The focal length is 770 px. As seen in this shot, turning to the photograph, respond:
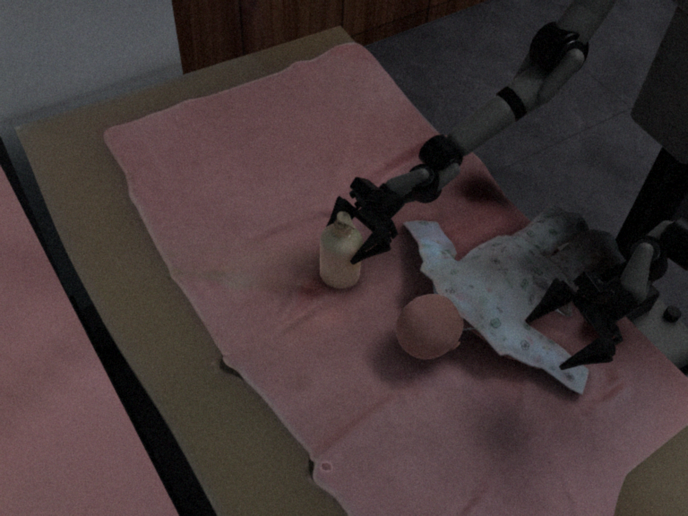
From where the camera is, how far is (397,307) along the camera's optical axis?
1432mm

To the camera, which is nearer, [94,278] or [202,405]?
[202,405]

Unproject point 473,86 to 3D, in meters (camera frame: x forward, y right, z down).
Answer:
(2.966, 0.496, -0.658)

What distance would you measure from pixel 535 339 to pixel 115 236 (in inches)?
32.20

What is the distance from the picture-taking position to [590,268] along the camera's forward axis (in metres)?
1.49

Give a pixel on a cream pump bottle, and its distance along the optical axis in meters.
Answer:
(333, 261), 1.385 meters

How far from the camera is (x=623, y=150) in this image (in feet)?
9.12

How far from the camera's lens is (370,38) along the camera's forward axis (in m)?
3.08

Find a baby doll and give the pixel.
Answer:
(514, 264)

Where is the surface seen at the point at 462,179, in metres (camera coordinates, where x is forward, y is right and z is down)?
(1.638, 0.251, -0.166)

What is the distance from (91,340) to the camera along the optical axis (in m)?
2.13

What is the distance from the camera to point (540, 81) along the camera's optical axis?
1.39 meters

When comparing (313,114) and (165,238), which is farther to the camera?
(313,114)

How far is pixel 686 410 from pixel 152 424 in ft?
4.39

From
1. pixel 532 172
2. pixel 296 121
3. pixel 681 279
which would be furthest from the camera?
pixel 532 172

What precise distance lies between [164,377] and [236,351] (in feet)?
0.43

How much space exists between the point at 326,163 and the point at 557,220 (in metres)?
0.49

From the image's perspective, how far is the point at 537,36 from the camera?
54.58 inches

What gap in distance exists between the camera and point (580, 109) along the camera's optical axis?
2908 mm
